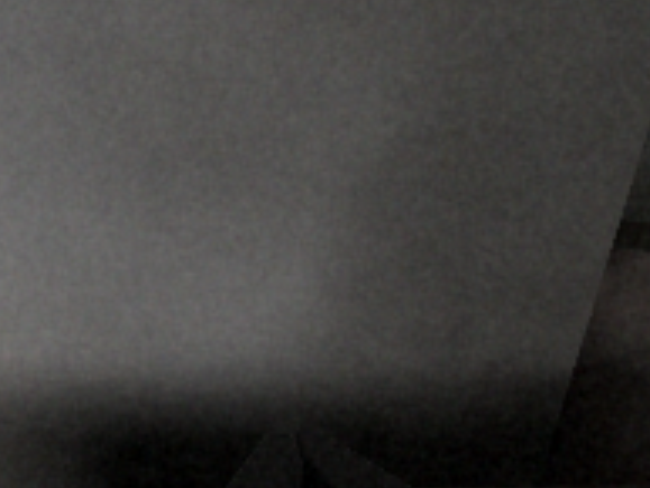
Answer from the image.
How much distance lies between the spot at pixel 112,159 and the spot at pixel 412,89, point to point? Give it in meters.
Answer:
0.052m
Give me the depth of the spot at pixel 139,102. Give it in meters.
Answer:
0.108m
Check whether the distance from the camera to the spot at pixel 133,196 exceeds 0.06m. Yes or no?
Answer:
Yes
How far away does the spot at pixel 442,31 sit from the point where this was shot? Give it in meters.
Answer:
0.110m
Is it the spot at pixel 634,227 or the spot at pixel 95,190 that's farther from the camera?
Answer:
The spot at pixel 634,227
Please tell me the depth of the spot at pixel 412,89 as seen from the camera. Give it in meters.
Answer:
0.113m
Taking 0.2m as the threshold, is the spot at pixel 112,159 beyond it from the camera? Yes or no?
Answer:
No
